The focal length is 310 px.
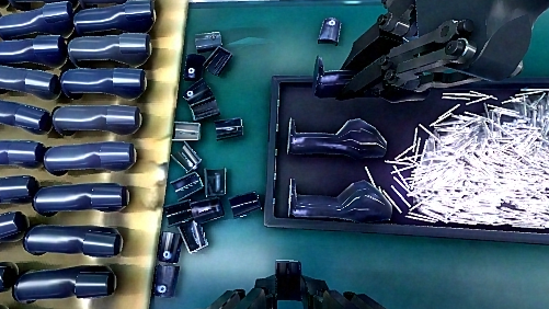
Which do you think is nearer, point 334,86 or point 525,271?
point 334,86

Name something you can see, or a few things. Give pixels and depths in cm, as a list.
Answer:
- loose cap [186, 157]: 31.1 cm
- navy blue handle [48, 285]: 24.1 cm

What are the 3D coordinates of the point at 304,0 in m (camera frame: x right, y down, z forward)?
(0.030, -0.174, 0.367)

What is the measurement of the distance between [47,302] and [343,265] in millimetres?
282

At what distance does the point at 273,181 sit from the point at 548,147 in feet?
0.802

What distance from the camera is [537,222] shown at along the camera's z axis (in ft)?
0.945

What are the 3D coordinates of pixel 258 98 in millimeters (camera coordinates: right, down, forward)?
(-21, -59, 332)

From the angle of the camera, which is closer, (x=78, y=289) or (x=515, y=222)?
(x=78, y=289)

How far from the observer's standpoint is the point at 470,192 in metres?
0.288

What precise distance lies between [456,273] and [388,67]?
0.643 ft

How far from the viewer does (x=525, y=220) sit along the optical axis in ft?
0.938

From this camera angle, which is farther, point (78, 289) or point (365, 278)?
point (365, 278)

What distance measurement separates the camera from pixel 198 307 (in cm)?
27.1

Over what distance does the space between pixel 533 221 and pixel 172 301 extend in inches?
12.75

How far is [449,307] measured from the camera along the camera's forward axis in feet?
0.900

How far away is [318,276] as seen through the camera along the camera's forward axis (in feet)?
0.920

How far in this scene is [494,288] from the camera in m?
0.279

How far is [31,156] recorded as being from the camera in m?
0.268
